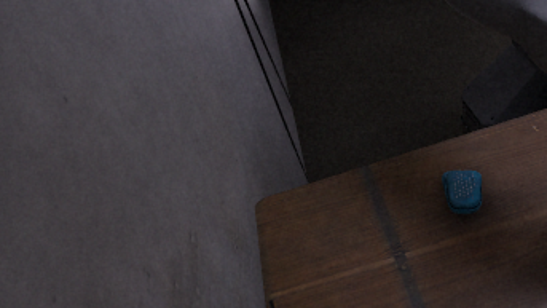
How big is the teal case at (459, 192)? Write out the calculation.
Real size ≈ 5.9 cm
Edges: (444, 192), (481, 192)
Apparent size = 481 − 444 = 37 px
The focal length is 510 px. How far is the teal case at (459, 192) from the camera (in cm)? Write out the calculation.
Distance from the camera = focal length × real size ÷ apparent size = 510 × 5.9 ÷ 37 = 81.3 cm
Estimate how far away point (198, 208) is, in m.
0.64
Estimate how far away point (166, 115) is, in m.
0.63
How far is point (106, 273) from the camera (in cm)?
38.2
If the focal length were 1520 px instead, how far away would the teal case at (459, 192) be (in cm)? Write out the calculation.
Distance from the camera = focal length × real size ÷ apparent size = 1520 × 5.9 ÷ 37 = 242.4 cm
